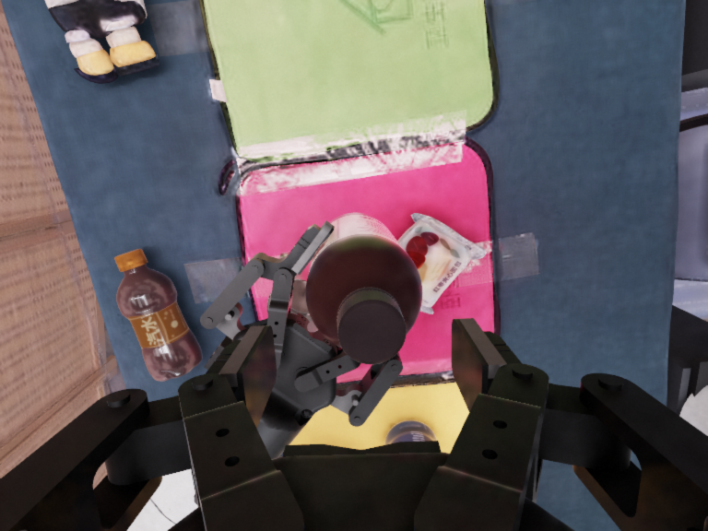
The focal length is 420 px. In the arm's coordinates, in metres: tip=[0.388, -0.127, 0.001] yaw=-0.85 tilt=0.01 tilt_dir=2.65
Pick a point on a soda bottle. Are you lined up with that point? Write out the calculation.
Soda bottle: at (154, 315)
Where the gripper would land: (362, 318)
Offset right in the image: about -0.241 m
Offset up in the image: about -0.097 m
Image right, in the arm's axes = (cos(yaw), sin(yaw)) = (cos(-0.85), sin(-0.85)) = (0.660, -0.751)
Image up, in the arm's axes = (-sin(yaw), cos(yaw)) = (0.751, 0.660)
Move = offset right * image right + offset up * image up = -0.241 * (0.660, -0.751) + (-0.097) * (0.751, 0.660) = (-0.232, 0.117) m
Target = tip + move = (0.388, -0.127) + (-0.232, 0.117) = (0.156, -0.010) m
Length of the move = sqrt((-0.232)^2 + 0.117^2) = 0.260 m
Lined up (within 0.02 m)? 0.260 >= 0.02, so no
